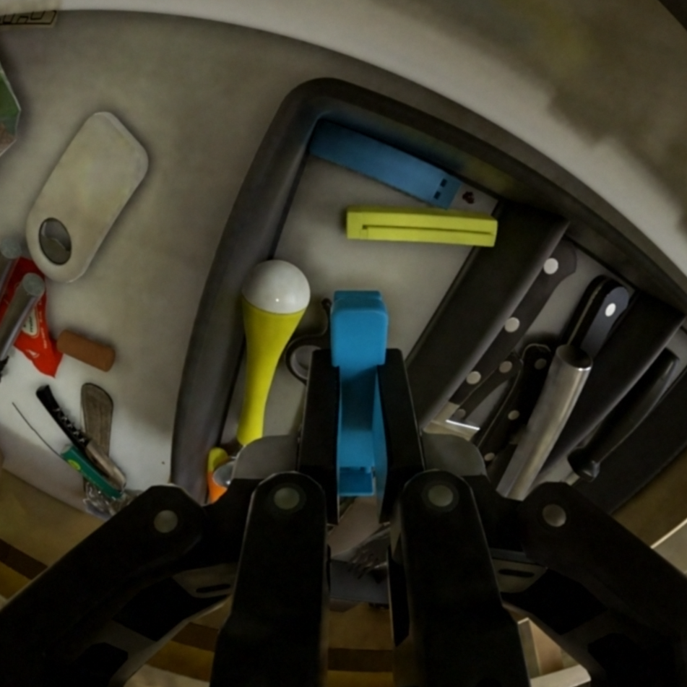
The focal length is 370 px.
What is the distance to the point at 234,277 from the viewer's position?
0.440 feet

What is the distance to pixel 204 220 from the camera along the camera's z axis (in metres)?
0.165

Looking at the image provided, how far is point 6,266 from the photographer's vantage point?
15.6 cm

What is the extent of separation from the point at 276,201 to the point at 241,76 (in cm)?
6.6

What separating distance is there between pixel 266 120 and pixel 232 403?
0.160m

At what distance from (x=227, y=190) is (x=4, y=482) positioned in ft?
1.718

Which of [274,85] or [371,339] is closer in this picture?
[371,339]

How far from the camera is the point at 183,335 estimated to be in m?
0.204

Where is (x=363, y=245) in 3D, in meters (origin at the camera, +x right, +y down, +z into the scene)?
(0.009, -0.043, 0.159)

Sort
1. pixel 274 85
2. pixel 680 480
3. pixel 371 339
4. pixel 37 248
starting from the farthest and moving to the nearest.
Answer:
pixel 680 480 → pixel 37 248 → pixel 274 85 → pixel 371 339

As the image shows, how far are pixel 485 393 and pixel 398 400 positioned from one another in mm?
138

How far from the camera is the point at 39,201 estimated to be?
0.146 meters

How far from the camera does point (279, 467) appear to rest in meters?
0.063

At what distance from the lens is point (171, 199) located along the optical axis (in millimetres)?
159

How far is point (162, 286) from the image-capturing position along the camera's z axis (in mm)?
186

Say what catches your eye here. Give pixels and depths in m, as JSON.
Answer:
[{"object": "metal utensil handle", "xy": [565, 391], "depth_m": 0.160}, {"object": "metal can opener", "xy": [27, 287], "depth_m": 0.160}, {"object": "white bottle opener", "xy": [113, 171], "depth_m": 0.140}, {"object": "knife", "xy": [597, 303], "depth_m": 0.158}]

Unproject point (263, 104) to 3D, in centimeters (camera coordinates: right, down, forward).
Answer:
(-3.5, -10.3, 13.4)

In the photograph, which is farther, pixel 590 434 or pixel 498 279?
pixel 590 434
